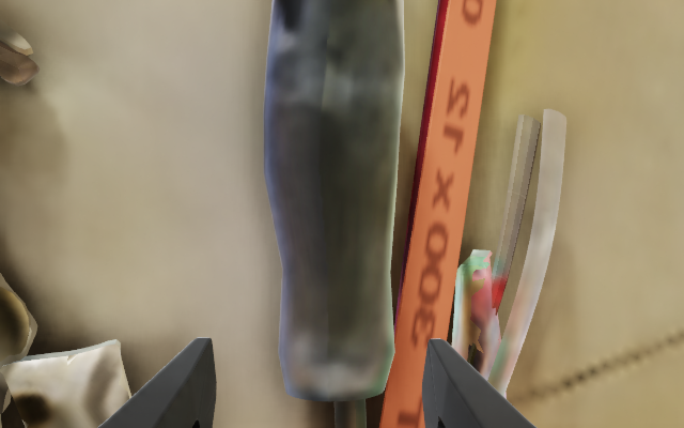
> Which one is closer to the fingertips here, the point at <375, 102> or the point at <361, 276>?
The point at <361, 276>.
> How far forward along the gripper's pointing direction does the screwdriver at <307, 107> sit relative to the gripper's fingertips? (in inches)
Roughly 1.4 inches.
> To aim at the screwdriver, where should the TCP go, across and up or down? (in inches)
0.1 inches left / 1.6 inches up.
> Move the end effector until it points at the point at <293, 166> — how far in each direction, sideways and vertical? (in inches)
0.2 inches left / 1.1 inches up.
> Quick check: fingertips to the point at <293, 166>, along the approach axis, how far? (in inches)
Roughly 1.2 inches.
